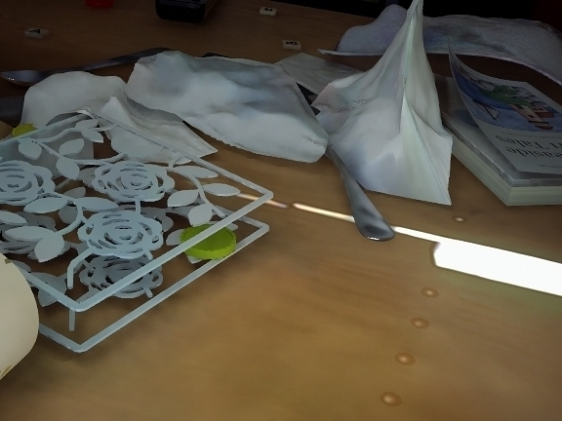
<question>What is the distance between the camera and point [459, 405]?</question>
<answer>Its depth is about 39.1 cm.</answer>
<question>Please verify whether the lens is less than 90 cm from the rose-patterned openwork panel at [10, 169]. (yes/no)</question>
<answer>Yes.</answer>
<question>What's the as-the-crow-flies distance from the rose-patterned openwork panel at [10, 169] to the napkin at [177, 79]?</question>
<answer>Estimated: 19.8 cm.</answer>
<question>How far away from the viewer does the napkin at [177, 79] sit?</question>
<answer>Roughly 63.8 cm from the viewpoint.</answer>
